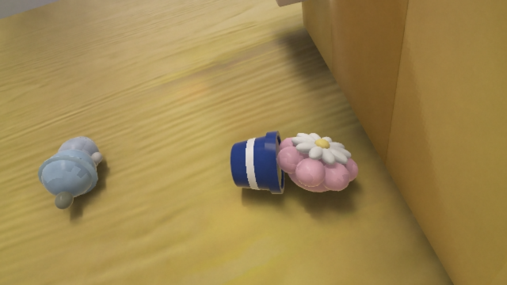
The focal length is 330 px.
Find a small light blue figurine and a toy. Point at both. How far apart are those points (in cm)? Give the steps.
Small light blue figurine: at (62, 181), depth ≈ 13.1 cm
Toy: at (270, 156), depth ≈ 11.2 cm
Gap across the image ≈ 8.2 cm
Depth gap = 13.1 - 11.2 = 1.9 cm
Total distance = sqrt(gap across the image^2 + depth gap^2) = sqrt(8.2^2 + 1.9^2) = 8.4 cm
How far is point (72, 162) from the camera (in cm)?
13.4
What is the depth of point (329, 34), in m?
0.163
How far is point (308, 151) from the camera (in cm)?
11.3
